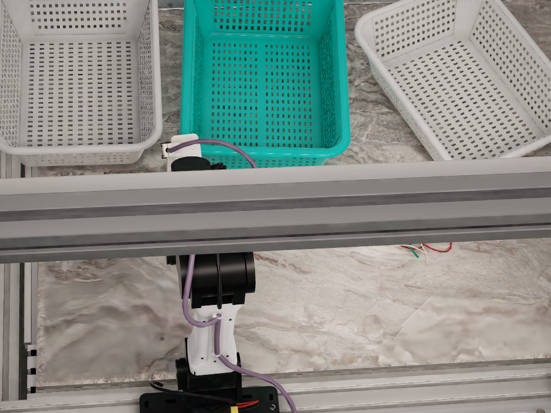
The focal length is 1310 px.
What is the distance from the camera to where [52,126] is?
215.0 centimetres

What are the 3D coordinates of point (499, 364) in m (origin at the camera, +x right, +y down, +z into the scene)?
(0.340, 0.241, 1.994)

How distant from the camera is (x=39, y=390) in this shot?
192.2cm

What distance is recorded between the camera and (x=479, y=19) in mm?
2262

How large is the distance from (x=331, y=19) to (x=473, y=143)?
0.317 meters

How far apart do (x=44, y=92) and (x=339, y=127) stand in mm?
502

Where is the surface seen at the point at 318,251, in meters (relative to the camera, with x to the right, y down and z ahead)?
(0.068, 0.070, 2.054)

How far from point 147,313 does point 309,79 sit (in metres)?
0.520

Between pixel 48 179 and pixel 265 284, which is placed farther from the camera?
pixel 265 284

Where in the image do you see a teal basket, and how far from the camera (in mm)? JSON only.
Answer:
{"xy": [318, 42], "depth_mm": 2271}

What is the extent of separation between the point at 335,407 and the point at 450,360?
19.1 cm

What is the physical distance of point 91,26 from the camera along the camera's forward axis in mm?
2238

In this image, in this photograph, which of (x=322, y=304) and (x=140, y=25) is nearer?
(x=322, y=304)

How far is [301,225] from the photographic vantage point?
915mm

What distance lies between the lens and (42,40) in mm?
2241

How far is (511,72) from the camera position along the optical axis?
222.4 centimetres

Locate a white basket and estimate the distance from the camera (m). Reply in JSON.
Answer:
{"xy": [21, 28], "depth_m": 2.218}

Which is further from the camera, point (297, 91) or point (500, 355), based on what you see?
point (297, 91)

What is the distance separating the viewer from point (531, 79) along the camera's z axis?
2187 mm
